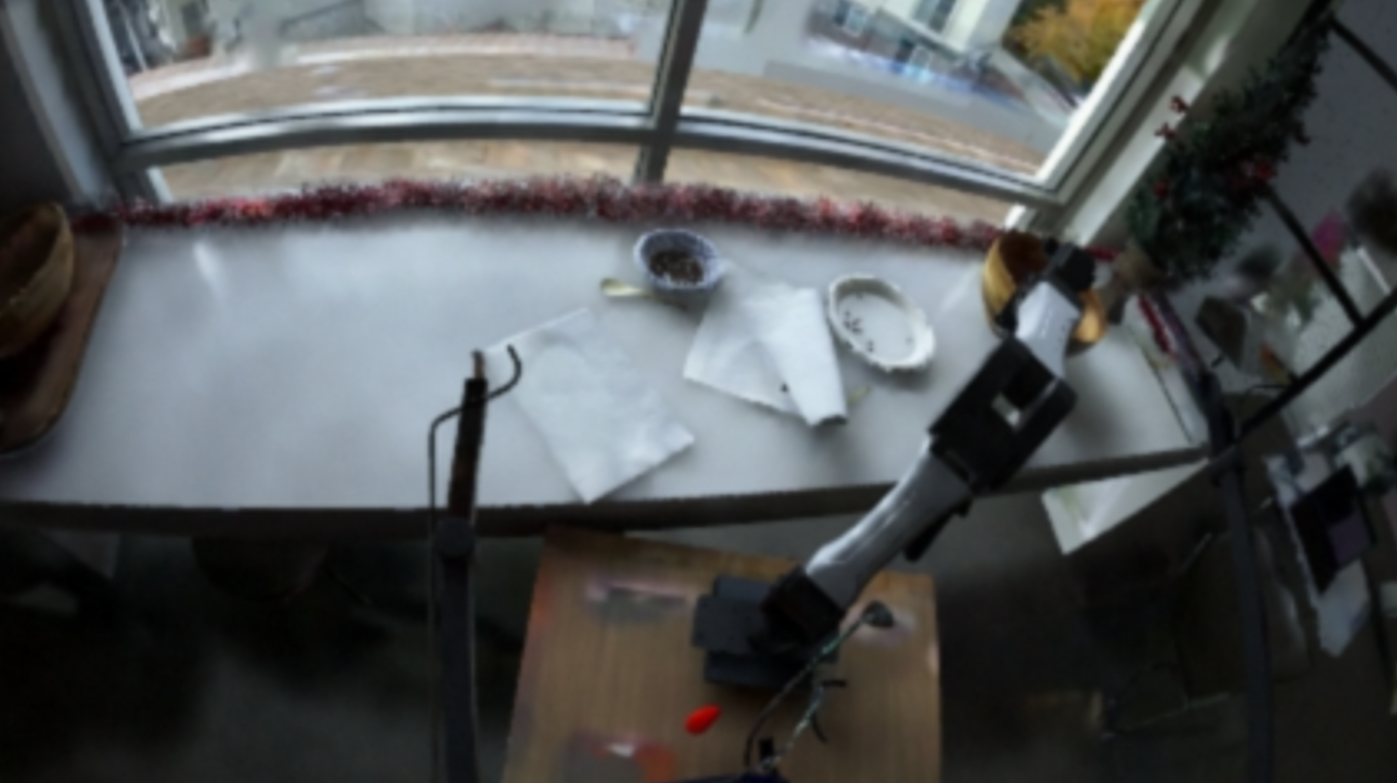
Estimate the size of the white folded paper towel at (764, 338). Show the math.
True size ≈ 22.9 cm
Edges: (703, 316), (839, 366)
Apparent size = √((839 − 703)² + (366 − 316)²) = 145 px
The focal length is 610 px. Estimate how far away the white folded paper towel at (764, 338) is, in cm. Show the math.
Distance = focal length × true size ÷ apparent size = 610 × 22.9 ÷ 145 = 96.3 cm
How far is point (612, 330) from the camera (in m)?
0.93
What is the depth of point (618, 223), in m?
1.06
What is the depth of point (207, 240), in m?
0.91
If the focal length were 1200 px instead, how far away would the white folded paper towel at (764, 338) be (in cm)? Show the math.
Distance = focal length × true size ÷ apparent size = 1200 × 22.9 ÷ 145 = 189.5 cm
